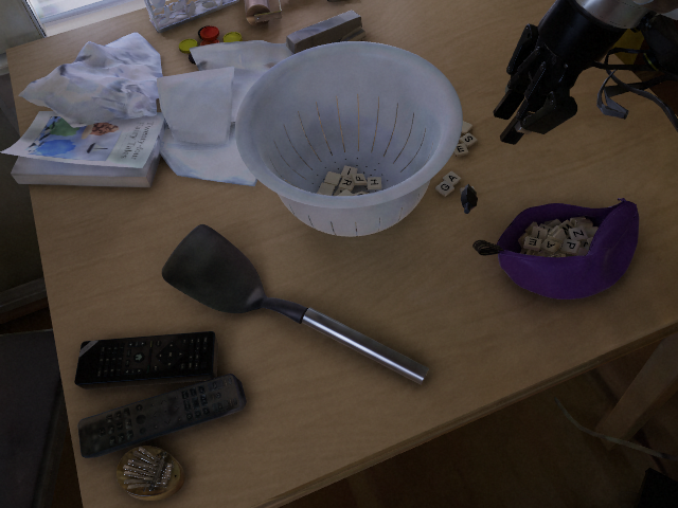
Q1. Estimate how far from the lens the paper towel at pixel (199, 118) is. A rough figure will do. Reply in plain English.
A1. The range from the camera to the paper towel at pixel (199, 118) is 97 centimetres.

Q2. Is the gap between the camera and the white colander bowl at pixel (279, 96) smaller than 100 centimetres?
A2. Yes.

Q3. Say the depth of the black remote at pixel (163, 360). A rough figure will do. Reply in plain English.
A3. The estimated depth of the black remote at pixel (163, 360) from the camera is 75 centimetres.

